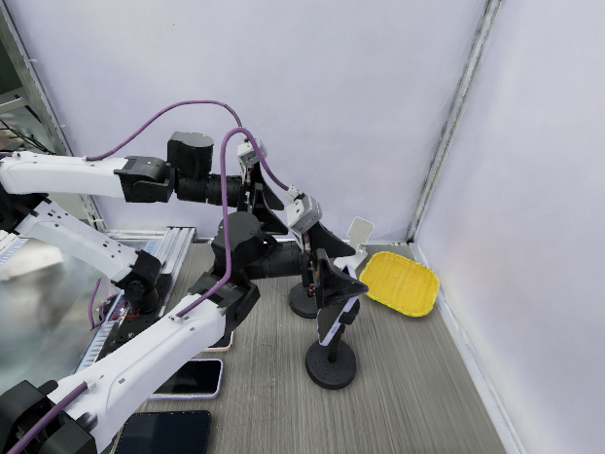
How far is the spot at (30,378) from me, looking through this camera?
60.4 cm.

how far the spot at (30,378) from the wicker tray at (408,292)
87.2 cm.

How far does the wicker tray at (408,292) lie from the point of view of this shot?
82.6 cm.

